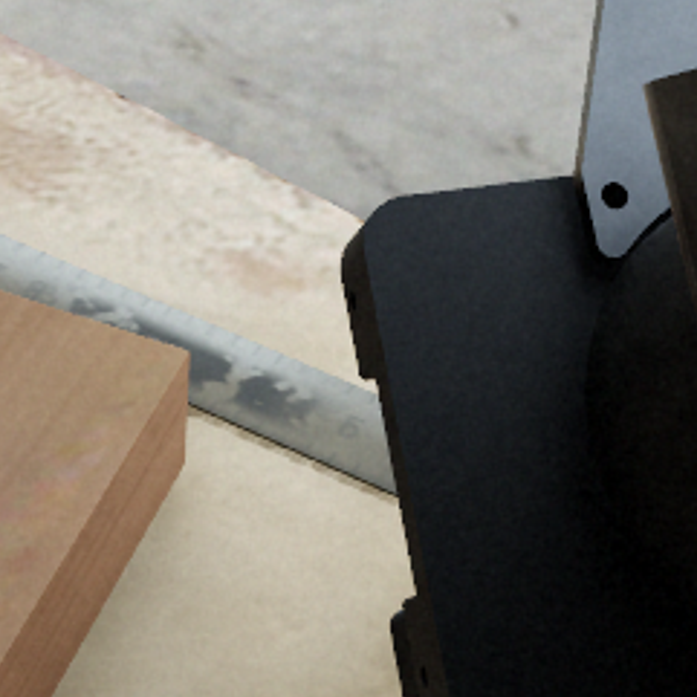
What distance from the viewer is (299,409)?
355mm

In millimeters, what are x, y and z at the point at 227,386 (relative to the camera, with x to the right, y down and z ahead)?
(-23, 7, 358)

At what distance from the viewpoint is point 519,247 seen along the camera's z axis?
0.740ft

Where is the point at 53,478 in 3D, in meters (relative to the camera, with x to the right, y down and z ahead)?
(-0.047, 0.020, 0.300)

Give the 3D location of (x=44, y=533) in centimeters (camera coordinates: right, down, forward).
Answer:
(-4.7, 2.8, 29.2)

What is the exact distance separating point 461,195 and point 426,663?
55mm

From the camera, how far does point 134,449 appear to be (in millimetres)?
307

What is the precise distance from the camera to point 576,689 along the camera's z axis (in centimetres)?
21.6

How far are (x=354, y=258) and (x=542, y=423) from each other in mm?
30

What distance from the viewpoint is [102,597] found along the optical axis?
0.316 m

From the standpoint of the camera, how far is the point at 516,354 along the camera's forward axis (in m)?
0.223

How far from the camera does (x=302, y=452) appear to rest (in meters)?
0.348

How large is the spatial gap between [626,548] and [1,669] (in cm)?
10.2

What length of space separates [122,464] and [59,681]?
0.036 m

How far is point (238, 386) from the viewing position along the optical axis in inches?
14.10

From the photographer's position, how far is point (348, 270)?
0.229m
